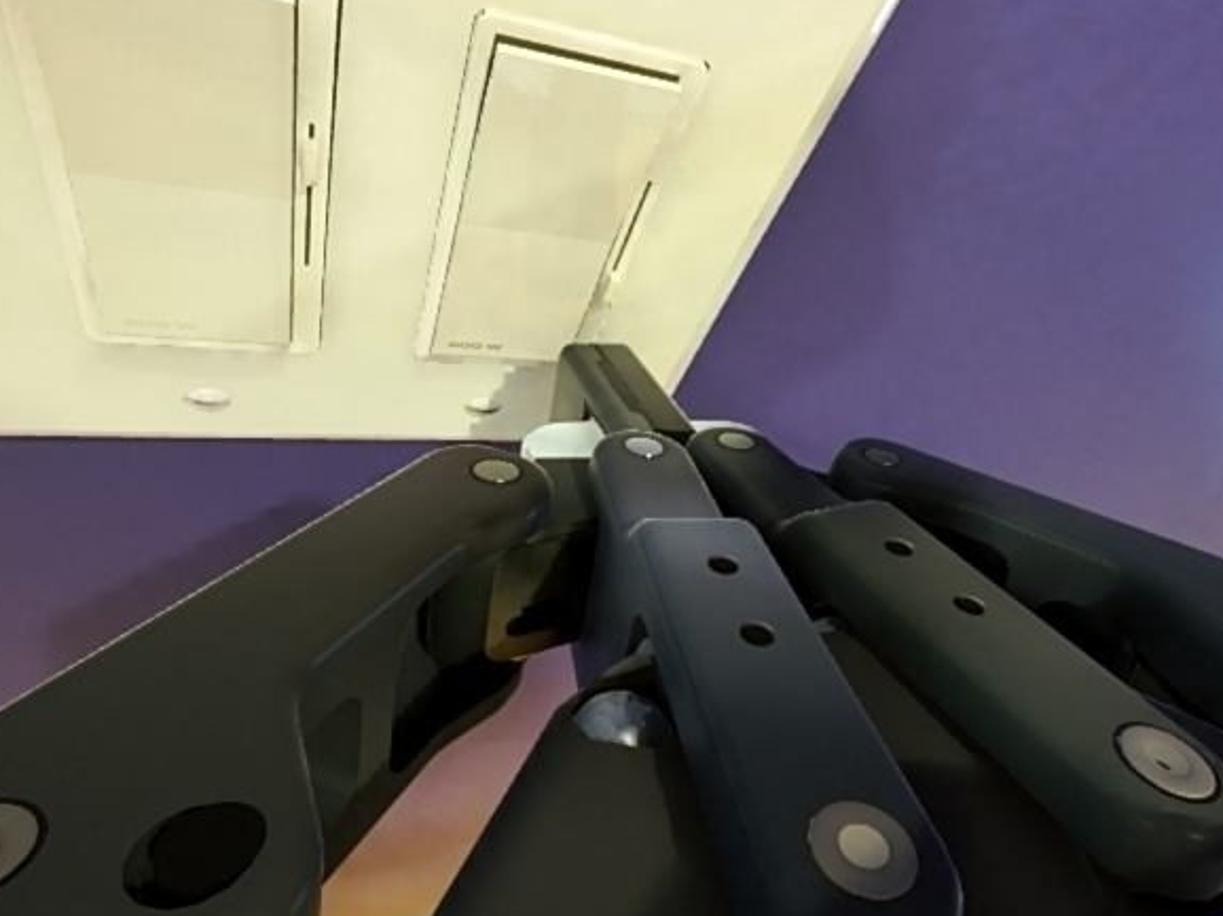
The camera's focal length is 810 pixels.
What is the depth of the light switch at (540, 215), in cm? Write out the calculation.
True size ≈ 2.4 cm
Endpoints: (461, 197), (617, 233)
Size in pixels = √((617 − 461)² + (233 − 197)²) = 160 px
Distance = focal length × true size / size in pixels = 810 × 2.4 / 160 = 12.2 cm
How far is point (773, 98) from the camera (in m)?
0.118
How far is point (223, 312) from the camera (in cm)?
12.3
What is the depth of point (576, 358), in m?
0.127
